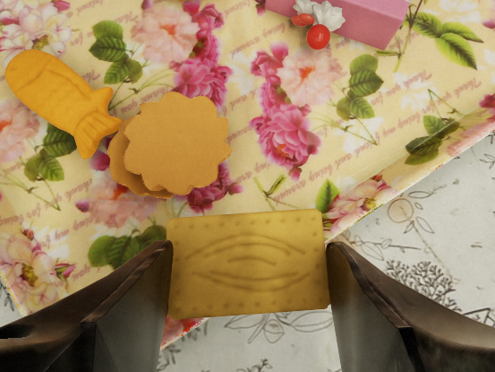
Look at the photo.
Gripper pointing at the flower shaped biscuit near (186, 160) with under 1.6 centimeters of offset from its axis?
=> No
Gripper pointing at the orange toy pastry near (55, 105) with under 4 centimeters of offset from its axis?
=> No
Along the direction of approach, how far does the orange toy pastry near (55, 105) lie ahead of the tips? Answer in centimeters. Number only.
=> 7.4
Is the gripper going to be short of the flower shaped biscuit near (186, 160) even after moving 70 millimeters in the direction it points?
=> No
